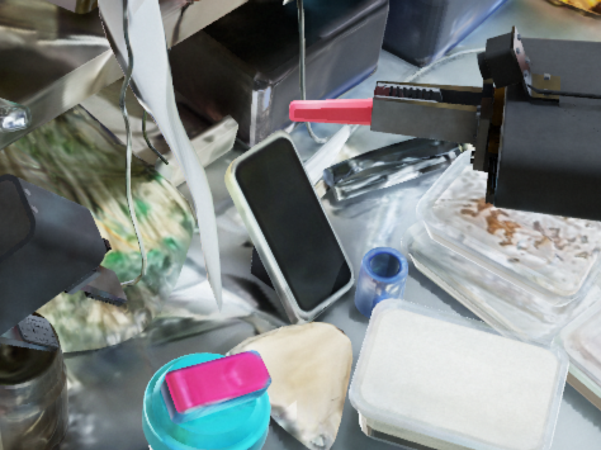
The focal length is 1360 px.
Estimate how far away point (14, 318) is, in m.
0.82
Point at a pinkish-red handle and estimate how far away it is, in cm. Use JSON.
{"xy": [317, 114], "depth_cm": 86.1}
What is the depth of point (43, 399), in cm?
104.5
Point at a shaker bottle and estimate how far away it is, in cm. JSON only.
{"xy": [230, 425], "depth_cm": 96.2}
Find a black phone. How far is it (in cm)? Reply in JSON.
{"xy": [275, 167], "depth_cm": 116.7}
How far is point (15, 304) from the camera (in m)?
0.81
